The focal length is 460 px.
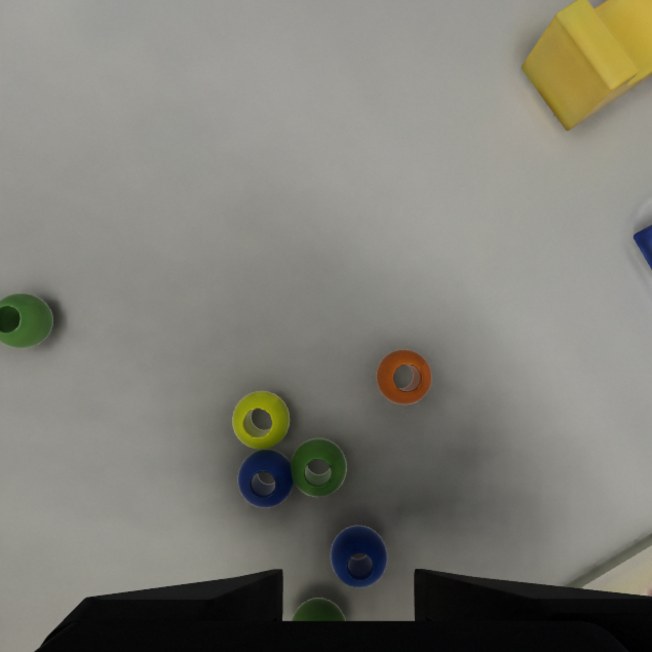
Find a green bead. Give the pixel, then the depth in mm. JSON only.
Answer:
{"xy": [331, 484], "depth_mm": 150}

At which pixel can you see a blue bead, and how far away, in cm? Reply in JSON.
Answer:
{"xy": [372, 571], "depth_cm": 14.8}

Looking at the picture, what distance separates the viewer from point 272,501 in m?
0.150

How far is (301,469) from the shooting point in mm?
150

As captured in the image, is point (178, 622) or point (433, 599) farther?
point (433, 599)

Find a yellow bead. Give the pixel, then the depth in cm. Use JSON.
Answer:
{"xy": [268, 404], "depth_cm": 15.2}

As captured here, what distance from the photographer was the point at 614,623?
0.058 m

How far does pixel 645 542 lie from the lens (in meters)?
0.160

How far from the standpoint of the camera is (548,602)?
0.199ft

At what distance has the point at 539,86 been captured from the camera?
0.556ft

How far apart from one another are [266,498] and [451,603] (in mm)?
70

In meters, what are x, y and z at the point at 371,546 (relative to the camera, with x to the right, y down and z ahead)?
(0.014, 0.071, 0.149)

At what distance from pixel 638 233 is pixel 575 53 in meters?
0.065

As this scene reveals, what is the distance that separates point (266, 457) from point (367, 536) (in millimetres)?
42

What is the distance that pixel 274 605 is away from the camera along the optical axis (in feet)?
0.358

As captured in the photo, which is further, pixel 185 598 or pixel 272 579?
pixel 272 579

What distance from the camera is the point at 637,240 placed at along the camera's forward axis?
0.167 metres

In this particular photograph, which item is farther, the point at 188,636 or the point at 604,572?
the point at 604,572

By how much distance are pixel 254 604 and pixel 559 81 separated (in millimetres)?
181

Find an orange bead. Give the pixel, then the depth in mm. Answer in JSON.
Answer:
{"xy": [411, 392], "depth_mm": 151}

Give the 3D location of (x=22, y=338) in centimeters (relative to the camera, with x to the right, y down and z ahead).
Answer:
(-10.1, 0.4, 15.5)
